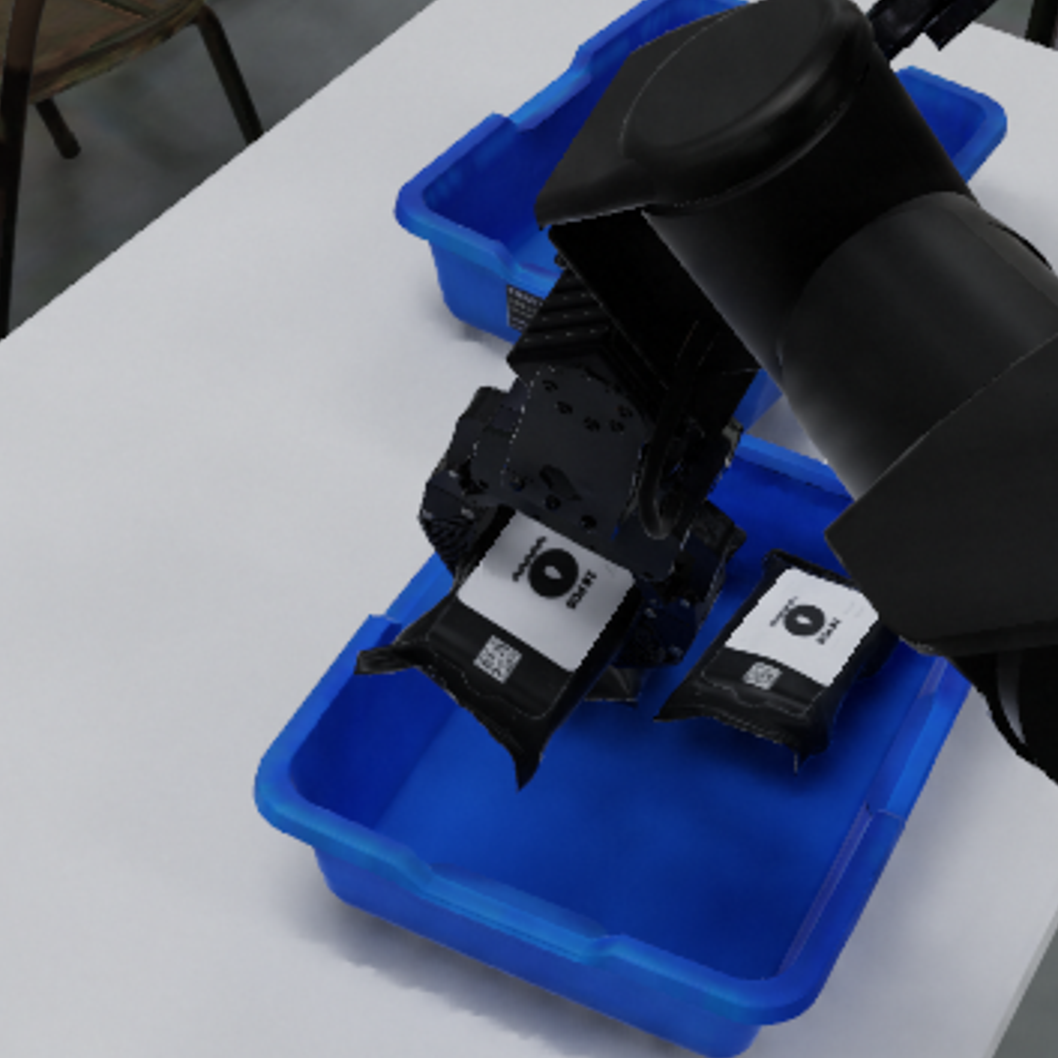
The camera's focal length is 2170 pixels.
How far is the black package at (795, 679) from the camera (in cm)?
102.4
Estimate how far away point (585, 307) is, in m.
0.639
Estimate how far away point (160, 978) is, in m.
0.874
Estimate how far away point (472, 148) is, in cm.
118.7
